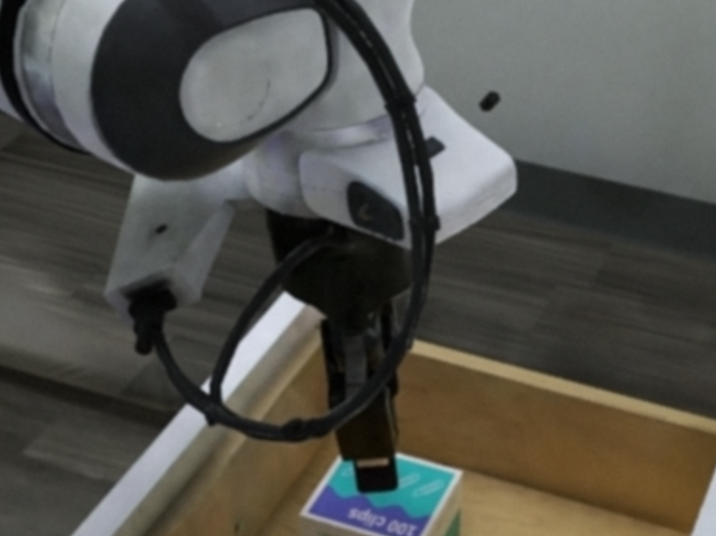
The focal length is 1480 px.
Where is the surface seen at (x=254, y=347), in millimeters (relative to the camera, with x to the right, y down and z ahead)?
(-61, 47, 883)

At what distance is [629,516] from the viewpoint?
0.908 metres

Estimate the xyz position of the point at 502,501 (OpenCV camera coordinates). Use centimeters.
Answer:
(9.1, 14.7, 92.2)

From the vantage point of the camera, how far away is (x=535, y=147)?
8.099ft

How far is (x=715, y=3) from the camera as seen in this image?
86.62 inches

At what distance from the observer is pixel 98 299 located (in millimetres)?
2344

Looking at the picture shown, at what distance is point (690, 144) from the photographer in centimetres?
234.0

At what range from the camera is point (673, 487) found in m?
0.881

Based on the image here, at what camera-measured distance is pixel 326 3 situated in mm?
525

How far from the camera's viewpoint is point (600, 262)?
242.1 centimetres

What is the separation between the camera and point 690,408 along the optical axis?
210.6 cm
